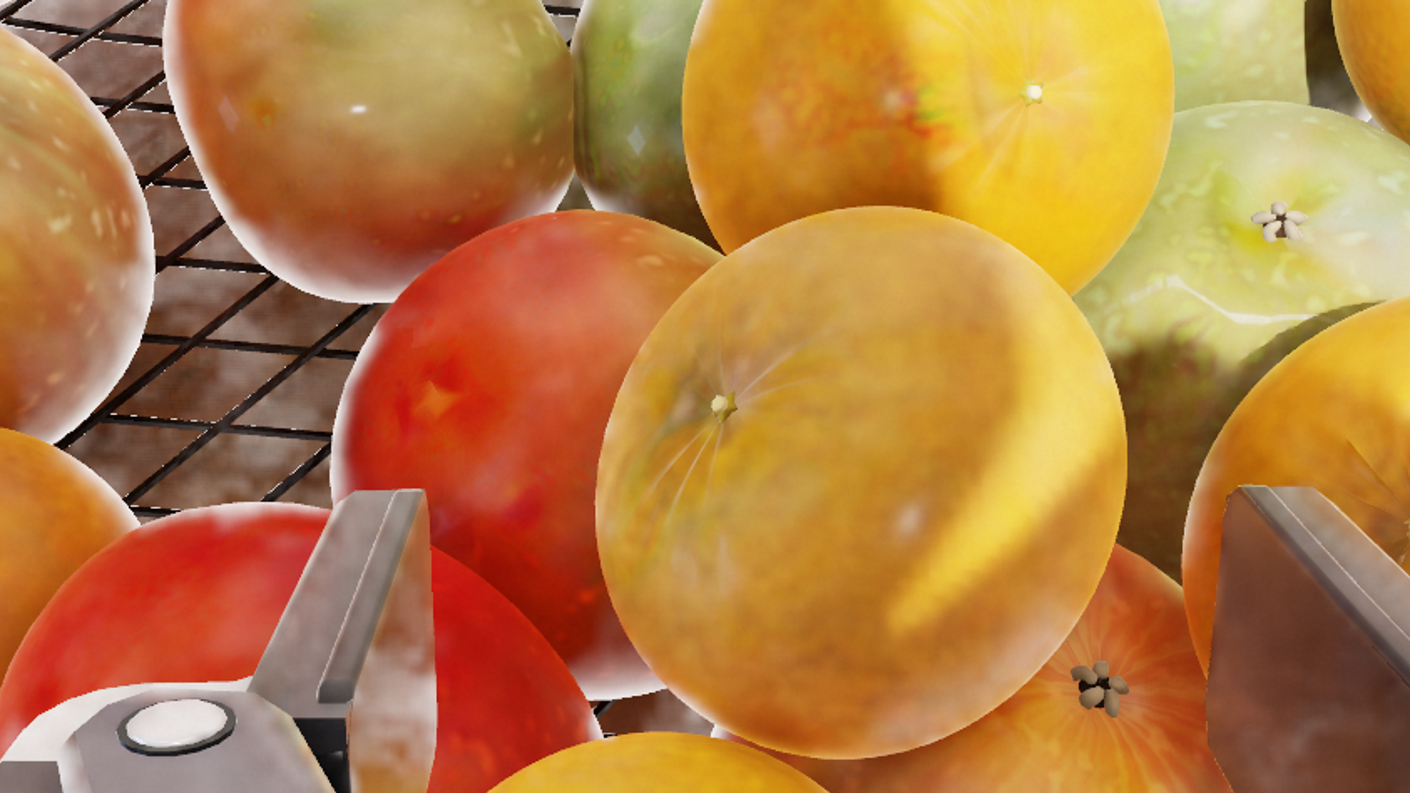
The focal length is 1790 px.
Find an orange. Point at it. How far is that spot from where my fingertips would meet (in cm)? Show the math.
Where the fingertips would meet: pixel (820, 589), depth: about 14.0 cm
Orange: pixel (929, 440), depth: about 15.0 cm
Ahead = object depth - fingertip depth = 15.0 - 14.0 = 1.0 cm
Right of the fingertips: about 1.0 cm
Down from the fingertips: about -1.2 cm
Straight-line distance = sqrt(ahead^2 + right^2 + down^2) = sqrt(1.0^2 + 1.0^2 + (-1.2)^2) = 1.9 cm
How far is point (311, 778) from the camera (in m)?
0.085
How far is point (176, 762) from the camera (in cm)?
8.6
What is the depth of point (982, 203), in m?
0.187
